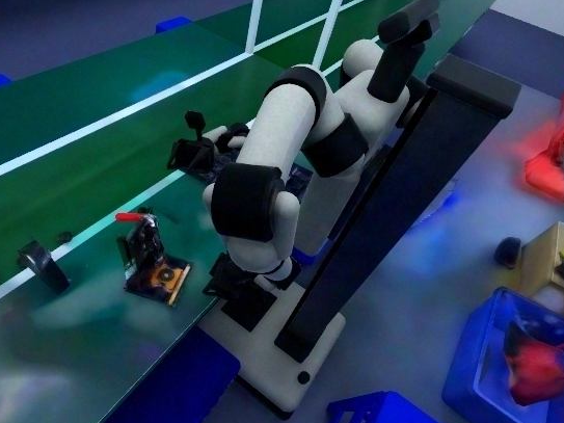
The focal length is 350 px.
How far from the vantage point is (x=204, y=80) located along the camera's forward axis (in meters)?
1.58

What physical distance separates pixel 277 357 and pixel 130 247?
78.5cm

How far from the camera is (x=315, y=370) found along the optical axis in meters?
1.26

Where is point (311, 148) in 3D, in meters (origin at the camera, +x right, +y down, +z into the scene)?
(0.040, -0.098, 0.582)

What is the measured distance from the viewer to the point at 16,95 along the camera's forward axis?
3.947 ft

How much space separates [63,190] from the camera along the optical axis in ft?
3.17

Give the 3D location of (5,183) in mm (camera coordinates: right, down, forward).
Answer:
(-816, -81, 930)

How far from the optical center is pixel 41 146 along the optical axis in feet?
3.49

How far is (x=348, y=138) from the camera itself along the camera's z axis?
0.57 meters

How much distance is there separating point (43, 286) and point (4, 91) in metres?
0.88

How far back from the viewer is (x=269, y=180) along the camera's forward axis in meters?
0.37

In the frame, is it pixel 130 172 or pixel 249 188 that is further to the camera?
pixel 130 172

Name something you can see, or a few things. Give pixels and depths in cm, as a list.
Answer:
- red-handled hand press (146, 265): 86.1 cm

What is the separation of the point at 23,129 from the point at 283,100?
1079 millimetres

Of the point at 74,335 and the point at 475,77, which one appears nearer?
the point at 475,77

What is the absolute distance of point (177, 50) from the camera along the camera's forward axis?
5.602 feet

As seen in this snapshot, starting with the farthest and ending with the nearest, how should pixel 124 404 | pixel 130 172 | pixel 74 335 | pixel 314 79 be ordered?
pixel 130 172, pixel 124 404, pixel 74 335, pixel 314 79

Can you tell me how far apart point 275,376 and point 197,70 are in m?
1.36
